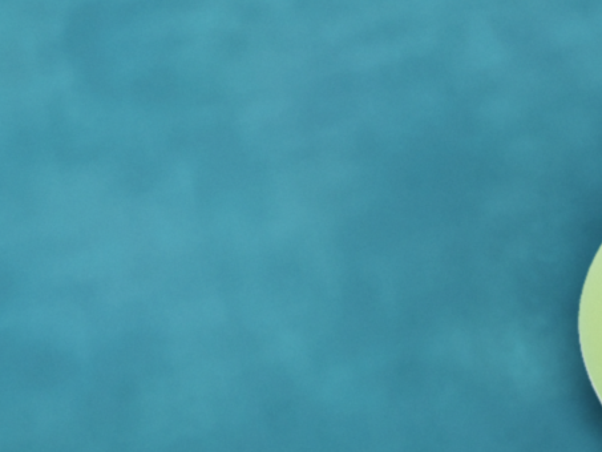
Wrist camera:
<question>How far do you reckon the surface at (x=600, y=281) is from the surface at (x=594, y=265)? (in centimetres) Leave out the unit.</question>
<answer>0.7</answer>
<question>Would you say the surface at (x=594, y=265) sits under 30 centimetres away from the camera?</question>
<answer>yes</answer>
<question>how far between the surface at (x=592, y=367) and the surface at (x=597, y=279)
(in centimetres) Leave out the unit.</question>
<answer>1.6</answer>
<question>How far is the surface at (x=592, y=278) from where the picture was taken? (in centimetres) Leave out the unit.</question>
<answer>18.6</answer>
